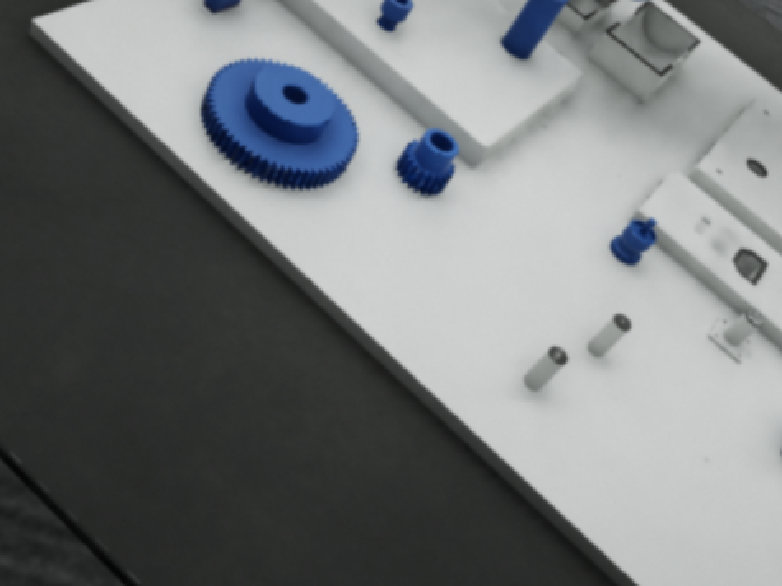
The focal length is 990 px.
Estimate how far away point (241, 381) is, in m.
0.319
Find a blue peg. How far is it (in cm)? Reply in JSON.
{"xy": [539, 0], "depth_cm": 46.3}
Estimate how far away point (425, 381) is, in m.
0.342
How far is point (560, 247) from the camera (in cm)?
42.1
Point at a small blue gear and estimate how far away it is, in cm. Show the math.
Position in the image: (435, 147)
Opposite edges: (412, 187), (448, 133)
Size in the image = √((448 − 412)² + (187 − 133)²) = 65 px
Actual size ≈ 2.7 cm
Distance from the camera = focal length × actual size / size in the image = 990 × 2.7 / 65 = 41.1 cm
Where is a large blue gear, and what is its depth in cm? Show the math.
Position in the image: (303, 114)
Opposite edges: (207, 88), (350, 159)
Size in the image = √((350 − 207)² + (159 − 88)²) = 160 px
Actual size ≈ 6.1 cm
Distance from the camera = focal length × actual size / size in the image = 990 × 6.1 / 160 = 37.7 cm
